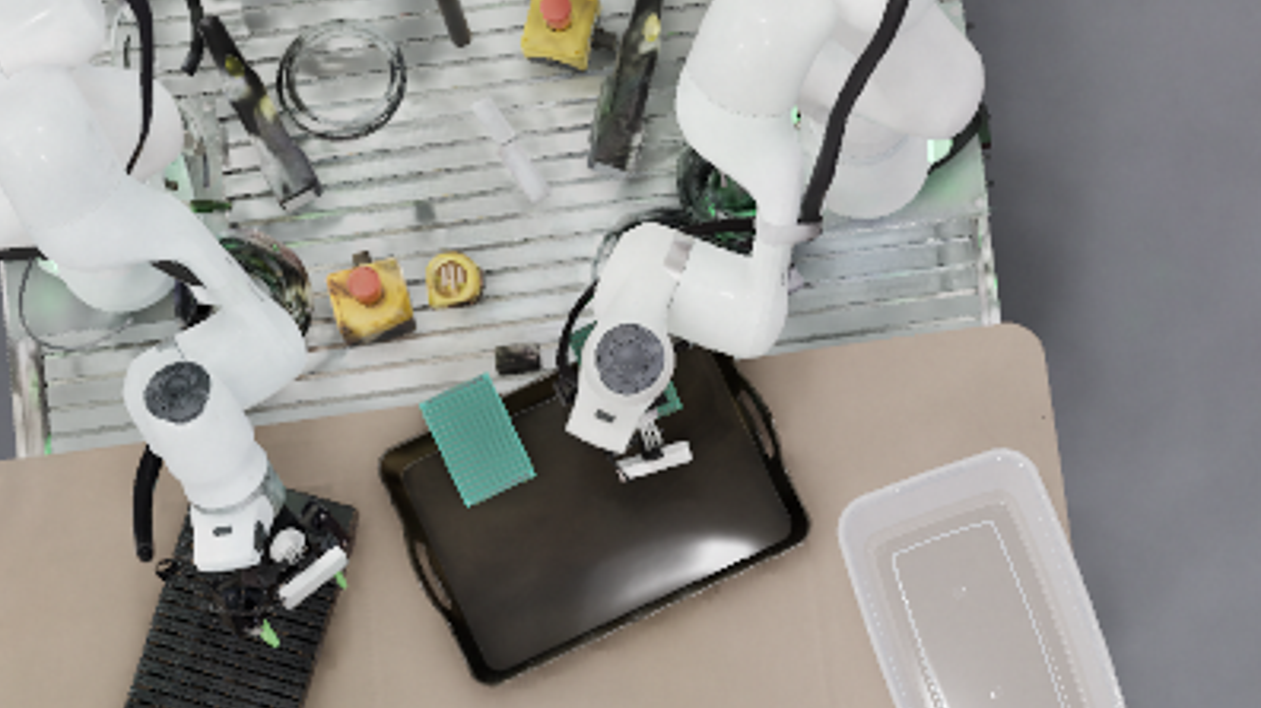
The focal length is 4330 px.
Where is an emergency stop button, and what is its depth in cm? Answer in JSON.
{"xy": [382, 306], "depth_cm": 467.4}
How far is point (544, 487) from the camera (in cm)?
455.0
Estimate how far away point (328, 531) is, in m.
4.394
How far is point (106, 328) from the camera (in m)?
4.749
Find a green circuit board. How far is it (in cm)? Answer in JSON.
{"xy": [474, 455], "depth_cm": 454.5}
